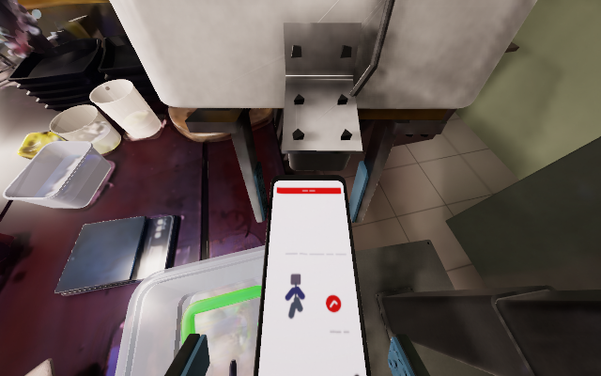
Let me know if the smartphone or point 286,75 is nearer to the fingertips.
The smartphone
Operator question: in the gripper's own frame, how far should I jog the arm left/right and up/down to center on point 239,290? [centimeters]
8 centimetres to the left, 9 centimetres down
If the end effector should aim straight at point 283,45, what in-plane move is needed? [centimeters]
1 centimetre to the left; 14 centimetres up
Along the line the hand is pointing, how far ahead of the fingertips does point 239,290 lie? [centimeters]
Around 13 centimetres
